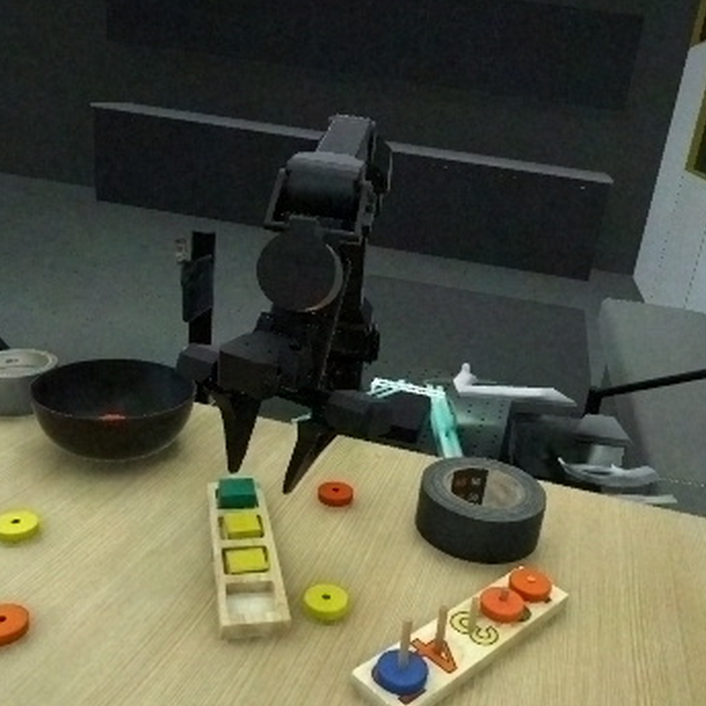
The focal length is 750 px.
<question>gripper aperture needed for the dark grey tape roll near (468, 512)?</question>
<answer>4.7 inches</answer>
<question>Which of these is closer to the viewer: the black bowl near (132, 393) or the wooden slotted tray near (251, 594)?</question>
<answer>the wooden slotted tray</answer>
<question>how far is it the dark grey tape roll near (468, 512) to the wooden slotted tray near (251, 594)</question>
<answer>8.3 inches</answer>
